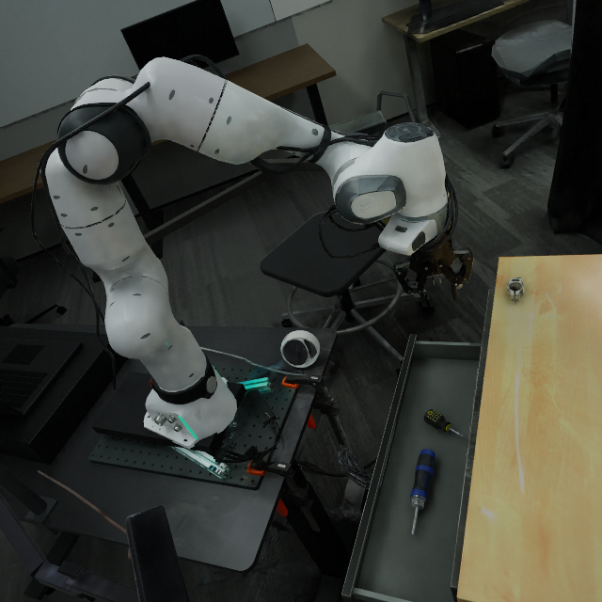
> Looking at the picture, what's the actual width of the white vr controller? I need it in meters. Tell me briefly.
Around 0.09 m, I'd say.
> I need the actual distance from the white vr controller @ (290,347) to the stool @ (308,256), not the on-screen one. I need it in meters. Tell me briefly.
About 0.84 m.
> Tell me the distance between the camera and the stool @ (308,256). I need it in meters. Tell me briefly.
Roughly 2.07 m from the viewpoint.
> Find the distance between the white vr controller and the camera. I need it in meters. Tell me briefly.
The white vr controller sits about 1.28 m away.
